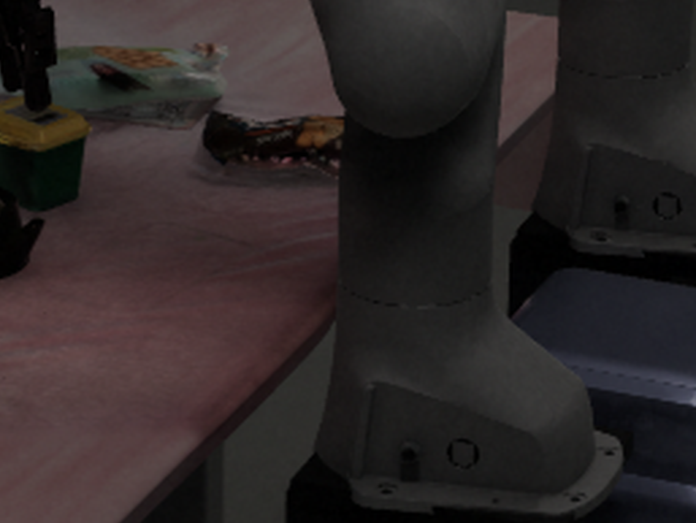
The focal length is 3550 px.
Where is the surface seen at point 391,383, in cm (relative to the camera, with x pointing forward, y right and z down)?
(249.5, 3.0, 8.6)

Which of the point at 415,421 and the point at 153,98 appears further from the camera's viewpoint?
the point at 153,98

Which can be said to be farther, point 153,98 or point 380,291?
point 153,98

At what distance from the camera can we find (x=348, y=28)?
2.35 m

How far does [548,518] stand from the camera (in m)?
2.48

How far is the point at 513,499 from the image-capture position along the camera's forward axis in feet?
8.21

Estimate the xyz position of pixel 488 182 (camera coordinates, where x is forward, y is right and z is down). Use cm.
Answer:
(248.3, 9.8, -5.5)

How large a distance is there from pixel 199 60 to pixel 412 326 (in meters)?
0.83

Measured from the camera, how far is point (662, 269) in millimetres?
2926

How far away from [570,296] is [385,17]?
522 millimetres

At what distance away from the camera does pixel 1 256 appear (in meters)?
2.88

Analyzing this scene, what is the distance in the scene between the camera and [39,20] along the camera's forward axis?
287.9 cm

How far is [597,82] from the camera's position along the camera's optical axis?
9.578 ft

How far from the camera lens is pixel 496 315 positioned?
253.2 cm

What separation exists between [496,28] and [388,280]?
0.631 ft

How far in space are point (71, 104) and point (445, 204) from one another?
82.8 centimetres

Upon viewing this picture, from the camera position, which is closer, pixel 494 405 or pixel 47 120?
pixel 494 405
